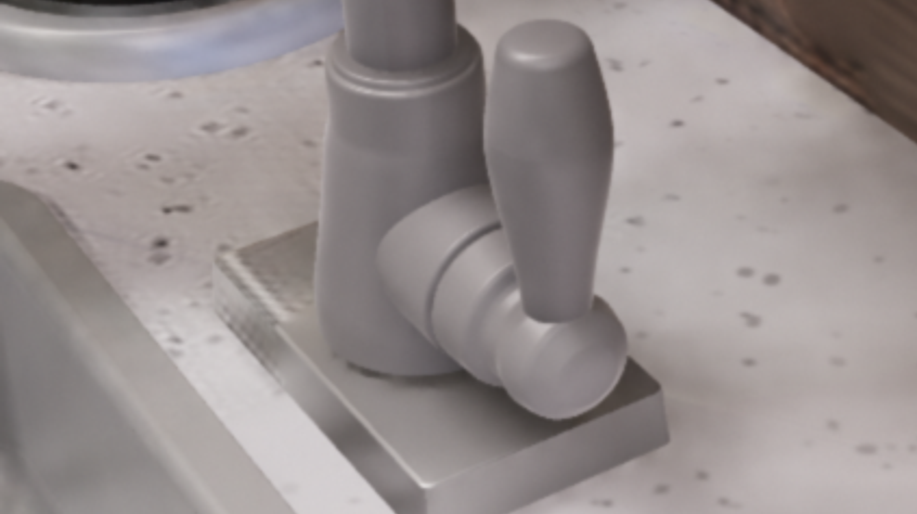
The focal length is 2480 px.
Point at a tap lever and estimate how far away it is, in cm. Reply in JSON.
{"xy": [551, 170], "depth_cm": 40.9}
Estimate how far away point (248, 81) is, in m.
0.59
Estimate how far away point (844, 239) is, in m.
0.54
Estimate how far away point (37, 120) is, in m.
0.58
